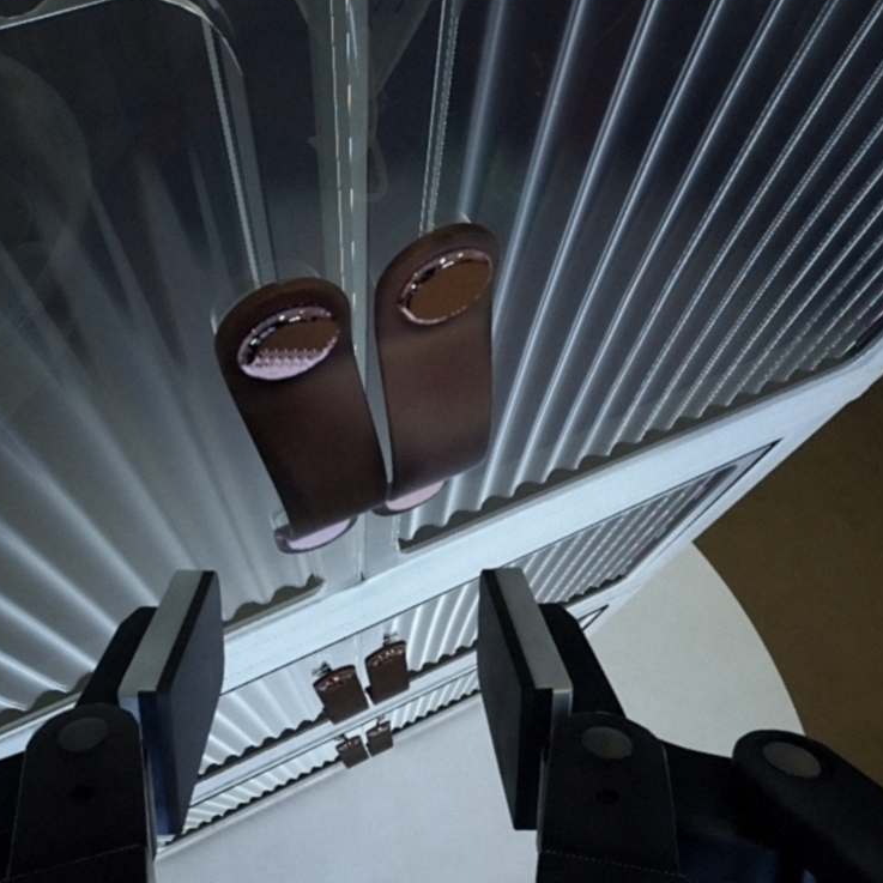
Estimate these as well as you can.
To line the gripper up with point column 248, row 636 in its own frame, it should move 3.4 centimeters left and 5.9 centimeters down.
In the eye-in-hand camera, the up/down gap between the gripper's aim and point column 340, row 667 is 12.9 centimeters down.
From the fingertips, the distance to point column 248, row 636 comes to 10.9 centimeters.
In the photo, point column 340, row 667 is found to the left of the gripper.
